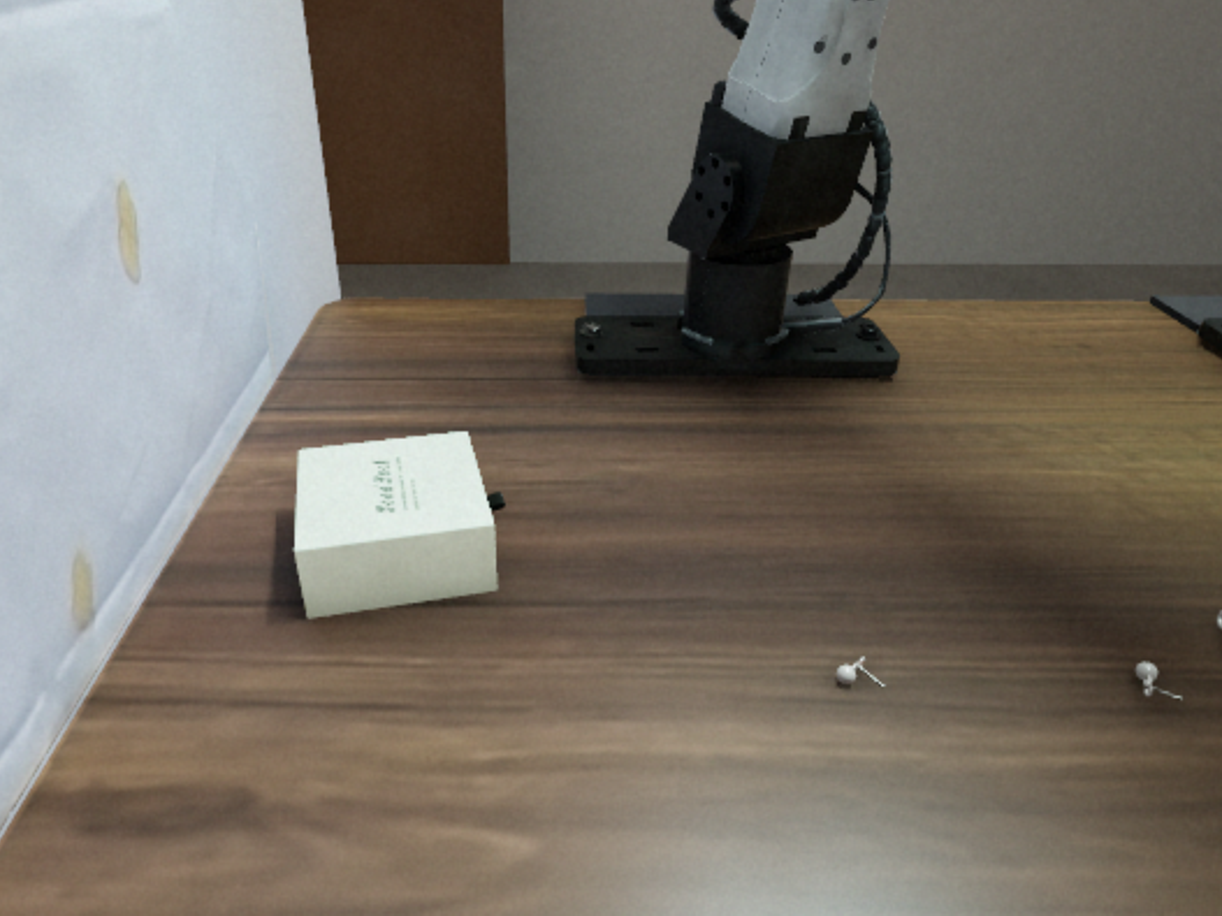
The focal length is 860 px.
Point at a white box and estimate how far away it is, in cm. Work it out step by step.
Pixel: (427, 536)
Edges: (294, 535), (491, 513)
Apparent size = sqrt((491 - 294)**2 + (535 - 513)**2) = 198 px
True size ~ 7.8 cm
Depth = focal length * true size / apparent size = 860 * 7.8 / 198 = 33.9 cm
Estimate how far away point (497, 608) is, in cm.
35.4
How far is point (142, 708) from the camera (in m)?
0.31
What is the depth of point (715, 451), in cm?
46.1
